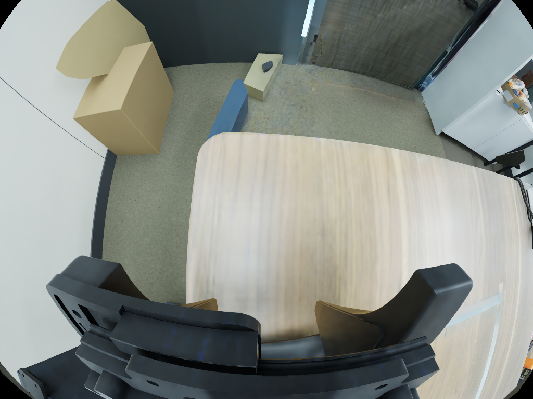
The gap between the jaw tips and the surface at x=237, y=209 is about 8.9 cm.
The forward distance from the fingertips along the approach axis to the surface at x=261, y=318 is 1.3 cm.
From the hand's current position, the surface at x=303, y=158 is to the right.
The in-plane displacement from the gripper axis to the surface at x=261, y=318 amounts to 0.5 cm left and 3.5 cm down.
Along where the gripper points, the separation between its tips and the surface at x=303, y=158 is 10.6 cm.
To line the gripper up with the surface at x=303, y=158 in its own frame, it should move 3.5 cm right and 8.5 cm up.
